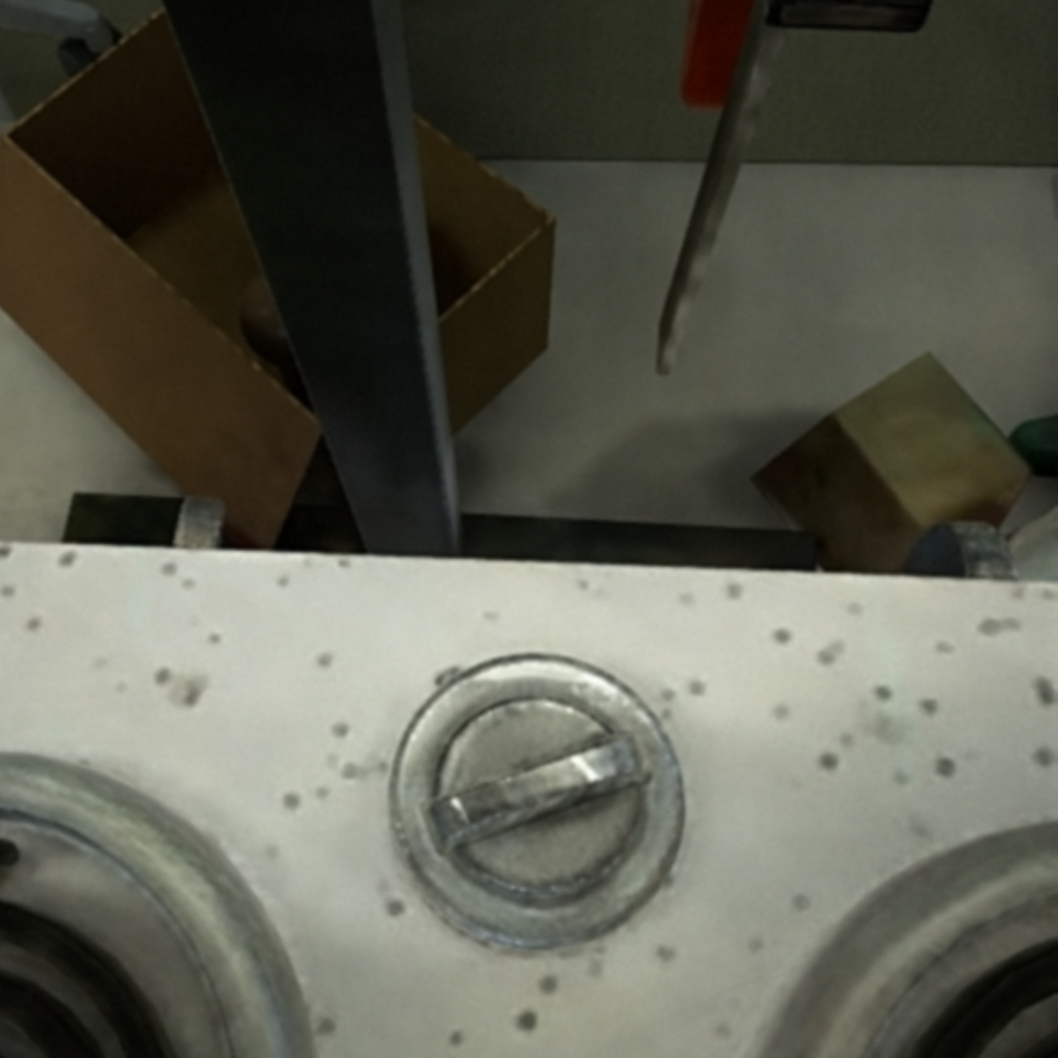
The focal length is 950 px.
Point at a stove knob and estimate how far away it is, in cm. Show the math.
Pixel: (577, 783)
Opposite edges: (440, 752), (629, 840)
Apparent size = √((629 − 440)² + (840 − 752)²) = 208 px
Actual size ≈ 3.6 cm
Distance from the camera = focal length × actual size / apparent size = 950 × 3.6 / 208 = 16.4 cm
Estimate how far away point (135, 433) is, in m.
0.776
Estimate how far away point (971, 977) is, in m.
0.154
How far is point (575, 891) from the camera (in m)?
0.166
